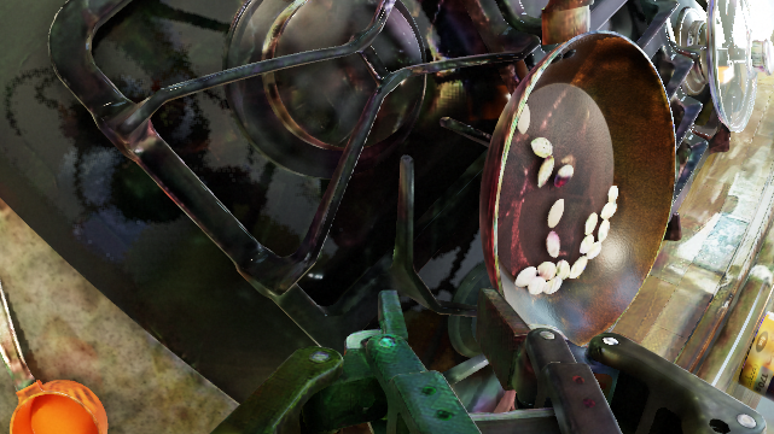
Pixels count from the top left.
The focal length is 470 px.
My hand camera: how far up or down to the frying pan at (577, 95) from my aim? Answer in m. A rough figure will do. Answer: up 0.09m
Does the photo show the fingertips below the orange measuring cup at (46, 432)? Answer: no
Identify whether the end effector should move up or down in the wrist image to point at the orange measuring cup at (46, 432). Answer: down
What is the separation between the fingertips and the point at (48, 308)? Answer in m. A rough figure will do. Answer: 0.20m
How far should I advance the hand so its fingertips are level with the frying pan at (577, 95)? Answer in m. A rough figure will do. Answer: 0.13m
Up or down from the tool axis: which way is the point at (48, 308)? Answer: down
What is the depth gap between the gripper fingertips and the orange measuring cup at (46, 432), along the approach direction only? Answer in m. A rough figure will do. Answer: 0.03m
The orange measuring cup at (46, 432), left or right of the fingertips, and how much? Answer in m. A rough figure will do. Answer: left 0.21m
